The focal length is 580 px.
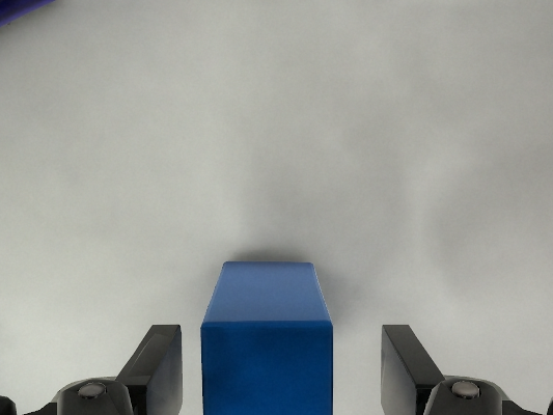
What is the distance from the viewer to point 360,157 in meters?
0.184

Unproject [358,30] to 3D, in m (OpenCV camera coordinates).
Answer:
(0.025, -0.055, 0.178)

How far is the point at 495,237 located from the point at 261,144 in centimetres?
8.1

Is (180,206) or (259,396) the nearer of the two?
(259,396)

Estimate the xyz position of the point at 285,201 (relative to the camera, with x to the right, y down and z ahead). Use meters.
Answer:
(0.003, -0.002, 0.186)

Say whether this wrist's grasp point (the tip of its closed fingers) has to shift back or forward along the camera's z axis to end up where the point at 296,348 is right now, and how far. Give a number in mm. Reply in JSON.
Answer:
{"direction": "back", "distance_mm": 22}

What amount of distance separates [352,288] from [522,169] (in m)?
0.066

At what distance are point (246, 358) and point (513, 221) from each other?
10.5cm

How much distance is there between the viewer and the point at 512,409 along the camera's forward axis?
0.106 m

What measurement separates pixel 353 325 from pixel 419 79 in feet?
0.269

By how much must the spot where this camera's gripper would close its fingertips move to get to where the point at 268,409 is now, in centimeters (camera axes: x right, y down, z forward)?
(-0.3, 0.7, -2.1)

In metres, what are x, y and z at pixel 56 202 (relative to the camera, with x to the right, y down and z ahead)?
(-0.070, -0.001, 0.186)

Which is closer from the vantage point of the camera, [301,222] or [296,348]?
[296,348]

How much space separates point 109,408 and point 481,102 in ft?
0.466

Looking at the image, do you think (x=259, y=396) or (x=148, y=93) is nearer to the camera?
(x=259, y=396)

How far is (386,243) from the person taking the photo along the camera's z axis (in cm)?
18.7

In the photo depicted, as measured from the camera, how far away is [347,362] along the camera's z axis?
19.3 cm

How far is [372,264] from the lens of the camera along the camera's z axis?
0.188 m

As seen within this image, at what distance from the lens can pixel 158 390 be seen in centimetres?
12.1

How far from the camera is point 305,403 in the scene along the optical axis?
13.1 cm

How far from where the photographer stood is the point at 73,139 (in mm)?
183

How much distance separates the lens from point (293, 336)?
12.9cm

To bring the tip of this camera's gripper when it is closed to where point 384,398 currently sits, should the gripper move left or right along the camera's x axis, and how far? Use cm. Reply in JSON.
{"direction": "right", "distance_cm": 2.5}

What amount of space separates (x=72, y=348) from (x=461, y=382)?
13.5 cm

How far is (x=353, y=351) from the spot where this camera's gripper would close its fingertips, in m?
0.049
